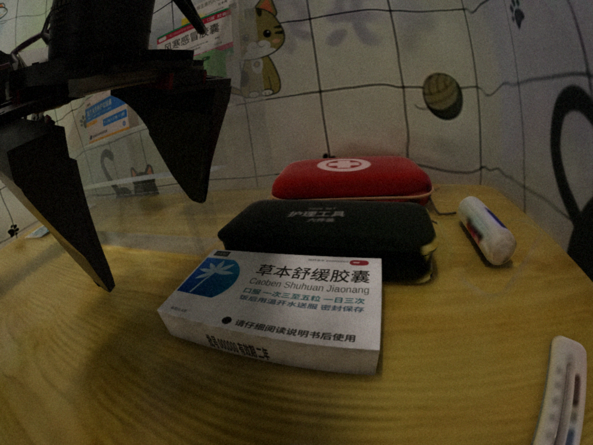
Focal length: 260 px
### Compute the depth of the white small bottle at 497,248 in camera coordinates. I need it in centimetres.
~15.7 cm.

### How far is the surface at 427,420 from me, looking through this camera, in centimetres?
~8.2 cm.

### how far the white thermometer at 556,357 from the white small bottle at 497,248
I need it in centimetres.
~9.7 cm.

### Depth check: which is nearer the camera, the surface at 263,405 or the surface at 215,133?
The surface at 263,405.

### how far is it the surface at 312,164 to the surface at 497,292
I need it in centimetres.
~25.6 cm.

